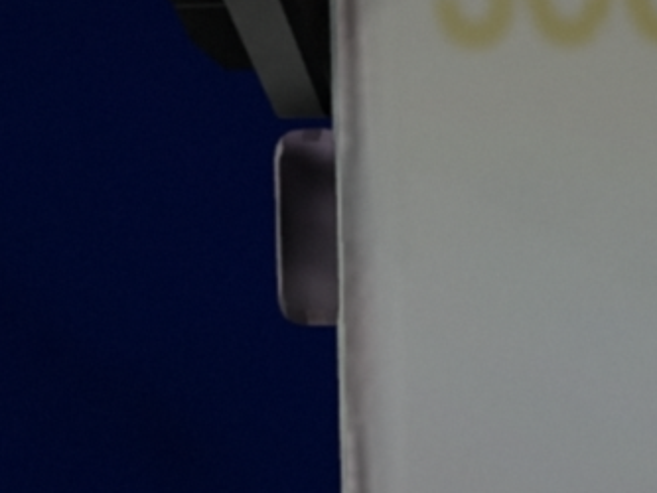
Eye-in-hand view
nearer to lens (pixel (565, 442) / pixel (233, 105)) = Pixel (565, 442)
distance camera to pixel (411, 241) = 0.122 m
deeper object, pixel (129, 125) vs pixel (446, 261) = Pixel (129, 125)
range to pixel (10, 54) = 0.300 m
